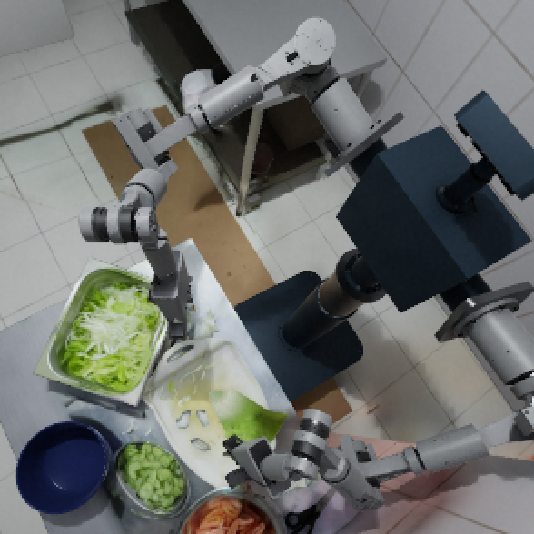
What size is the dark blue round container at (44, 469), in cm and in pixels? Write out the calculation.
True size: about 19.5 cm
Edges: (32, 437), (92, 497)
Apparent size = sqrt((92 - 32)^2 + (497 - 437)^2) = 85 px
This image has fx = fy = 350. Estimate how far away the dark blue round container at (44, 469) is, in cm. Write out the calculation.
Depth = focal length * true size / apparent size = 350 * 19.5 / 85 = 80.3 cm
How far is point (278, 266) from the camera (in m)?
2.078
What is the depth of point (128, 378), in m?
0.910
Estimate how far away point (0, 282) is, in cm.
185.1
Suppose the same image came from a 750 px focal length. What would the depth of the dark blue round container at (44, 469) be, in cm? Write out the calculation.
Depth = focal length * true size / apparent size = 750 * 19.5 / 85 = 172.1 cm
